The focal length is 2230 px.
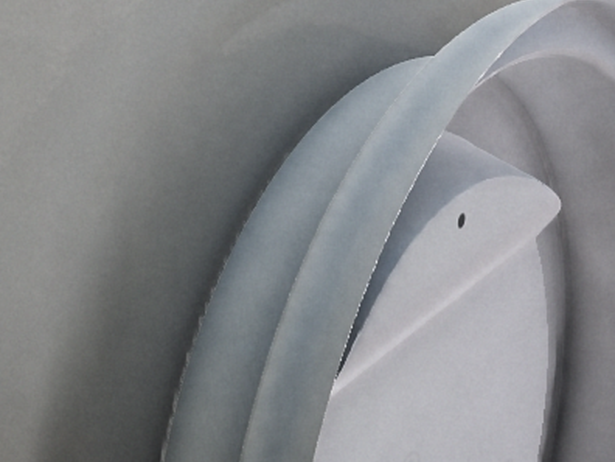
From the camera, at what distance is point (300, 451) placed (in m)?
0.163

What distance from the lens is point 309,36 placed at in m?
0.186

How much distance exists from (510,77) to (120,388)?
0.198 ft

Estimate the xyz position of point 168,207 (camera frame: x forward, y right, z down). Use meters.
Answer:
(0.172, -0.011, -0.002)

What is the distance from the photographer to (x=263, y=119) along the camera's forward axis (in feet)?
0.597

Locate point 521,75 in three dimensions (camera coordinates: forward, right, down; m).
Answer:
(0.213, 0.020, -0.015)

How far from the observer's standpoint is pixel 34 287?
0.523 ft

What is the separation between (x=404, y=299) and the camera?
0.189 m

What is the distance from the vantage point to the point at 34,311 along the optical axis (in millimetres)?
160

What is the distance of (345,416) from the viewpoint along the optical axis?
7.74 inches

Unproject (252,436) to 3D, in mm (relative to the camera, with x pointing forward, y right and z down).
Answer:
(165, -4, 15)

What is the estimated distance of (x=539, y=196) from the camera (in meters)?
0.208

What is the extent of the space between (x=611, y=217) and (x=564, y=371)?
0.064 ft

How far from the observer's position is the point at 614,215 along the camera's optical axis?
23.0 centimetres
